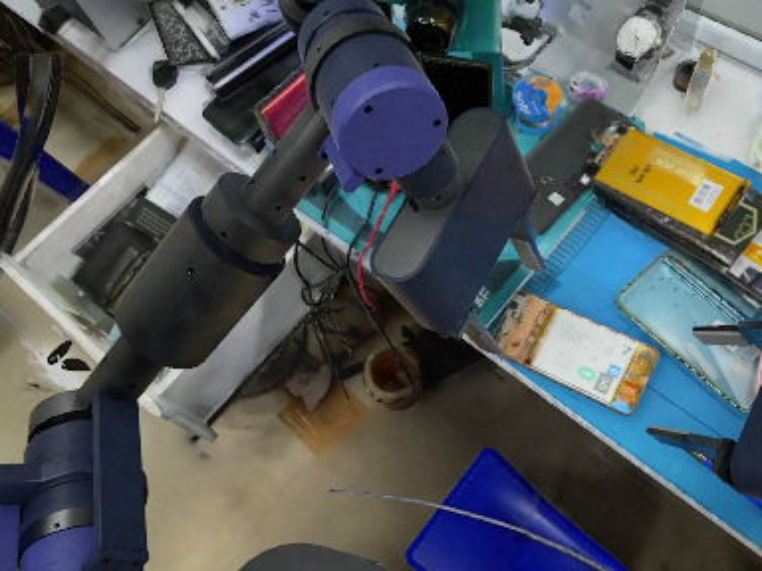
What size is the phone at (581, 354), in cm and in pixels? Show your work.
Real size ≈ 14.8 cm
Endpoints: (502, 316), (646, 385)
Size in pixels = √((646 − 502)² + (385 − 316)²) = 160 px
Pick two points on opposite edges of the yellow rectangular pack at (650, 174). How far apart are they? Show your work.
Real size ≈ 15.3 cm
Endpoints: (589, 150), (734, 208)
Size in pixels = √((734 − 589)² + (208 − 150)²) = 156 px
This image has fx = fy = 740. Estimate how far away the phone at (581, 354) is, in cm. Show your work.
Depth = focal length × real size ÷ size in pixels = 740 × 14.8 ÷ 160 = 68.5 cm
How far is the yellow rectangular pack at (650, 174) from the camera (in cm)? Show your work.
Depth = focal length × real size ÷ size in pixels = 740 × 15.3 ÷ 156 = 72.6 cm
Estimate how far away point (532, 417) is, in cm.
140.7
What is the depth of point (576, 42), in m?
0.801
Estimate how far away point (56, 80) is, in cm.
77.9
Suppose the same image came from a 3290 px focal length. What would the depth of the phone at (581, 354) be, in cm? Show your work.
Depth = focal length × real size ÷ size in pixels = 3290 × 14.8 ÷ 160 = 304.3 cm
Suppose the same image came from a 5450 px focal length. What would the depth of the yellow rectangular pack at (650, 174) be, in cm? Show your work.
Depth = focal length × real size ÷ size in pixels = 5450 × 15.3 ÷ 156 = 534.5 cm
